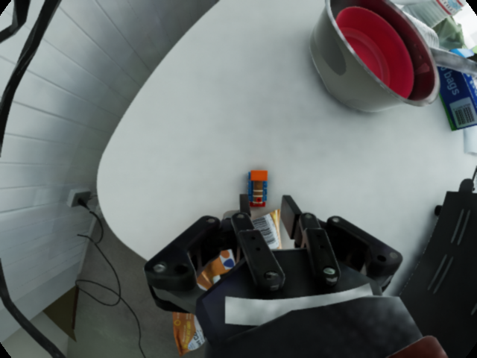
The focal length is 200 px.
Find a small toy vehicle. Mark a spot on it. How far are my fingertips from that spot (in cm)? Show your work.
Where the fingertips would meet: at (263, 204), depth ≈ 17.1 cm
Small toy vehicle: at (258, 198), depth ≈ 18.0 cm
Forward = object depth - fingertip depth = 18.0 - 17.1 = 0.9 cm
Right of the fingertips ≈ -0.4 cm
Down from the fingertips ≈ -0.5 cm
Total distance = √(forward² + right² + down²) = √(0.9² + (-0.4)² + (-0.5)²) = 1.1 cm
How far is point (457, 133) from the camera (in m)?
0.208
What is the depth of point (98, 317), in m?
0.928
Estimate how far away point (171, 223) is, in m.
0.194
